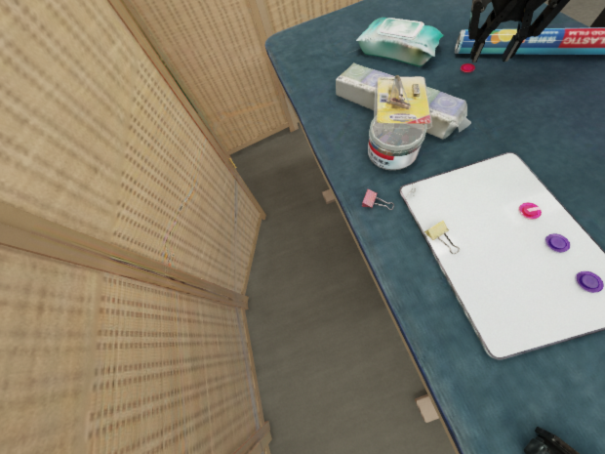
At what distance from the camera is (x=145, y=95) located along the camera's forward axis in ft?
1.889

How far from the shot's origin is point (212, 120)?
4.351ft

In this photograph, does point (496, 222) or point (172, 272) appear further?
point (172, 272)

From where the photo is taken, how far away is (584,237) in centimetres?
36.1

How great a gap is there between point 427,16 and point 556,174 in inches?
22.37

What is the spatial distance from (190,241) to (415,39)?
2.662 ft

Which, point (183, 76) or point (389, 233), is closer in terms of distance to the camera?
point (389, 233)

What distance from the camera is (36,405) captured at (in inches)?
12.67

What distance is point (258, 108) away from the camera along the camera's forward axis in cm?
138.3

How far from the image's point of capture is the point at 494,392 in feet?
1.017

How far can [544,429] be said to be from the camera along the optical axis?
0.288 metres

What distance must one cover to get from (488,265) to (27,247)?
0.704 metres

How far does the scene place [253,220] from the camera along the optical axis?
1.212 metres

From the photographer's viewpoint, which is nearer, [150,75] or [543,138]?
[543,138]

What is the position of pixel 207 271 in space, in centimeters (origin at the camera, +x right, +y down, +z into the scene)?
(-33.4, 15.8, 85.0)

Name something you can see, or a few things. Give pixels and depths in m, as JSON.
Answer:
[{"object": "green wet wipes pack", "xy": [408, 33], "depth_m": 0.562}, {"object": "whiteboard", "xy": [482, 196], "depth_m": 0.416}]

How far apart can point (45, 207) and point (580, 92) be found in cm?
101.8

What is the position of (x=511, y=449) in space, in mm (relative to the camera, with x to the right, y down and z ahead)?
(251, 267, 286)
